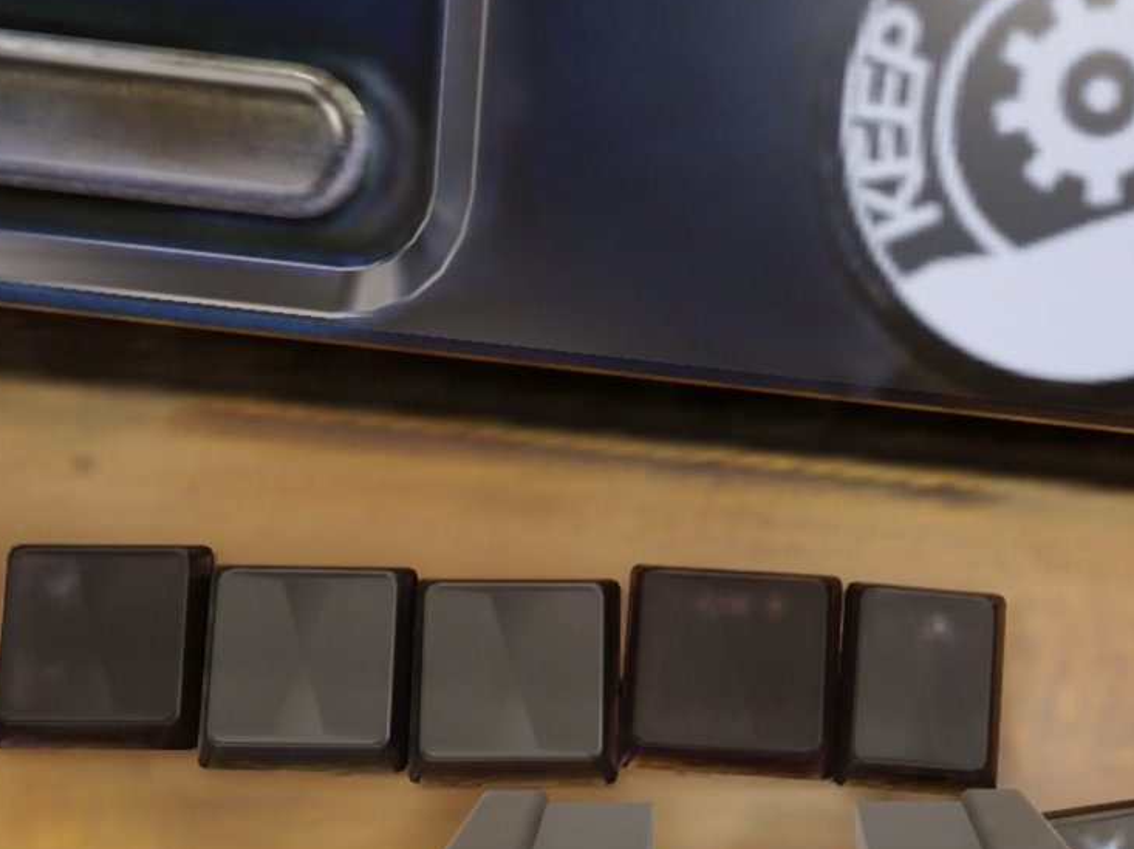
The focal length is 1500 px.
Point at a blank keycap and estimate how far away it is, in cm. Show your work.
Pixel: (528, 651)
Edge pixels: (411, 679), (620, 683)
Size in pixels = √((620 − 411)² + (683 − 679)²) = 209 px
Actual size ≈ 1.8 cm
Distance from the camera = focal length × actual size / size in pixels = 1500 × 1.8 / 209 = 12.9 cm
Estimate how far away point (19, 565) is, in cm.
12.8
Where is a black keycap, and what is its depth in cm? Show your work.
Pixel: (107, 639)
Edge pixels: (98, 749), (103, 542)
Size in pixels = √((103 − 98)² + (749 − 542)²) = 207 px
Actual size ≈ 1.8 cm
Distance from the camera = focal length × actual size / size in pixels = 1500 × 1.8 / 207 = 13.0 cm
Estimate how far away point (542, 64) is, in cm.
10.6
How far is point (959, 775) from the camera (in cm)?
12.6
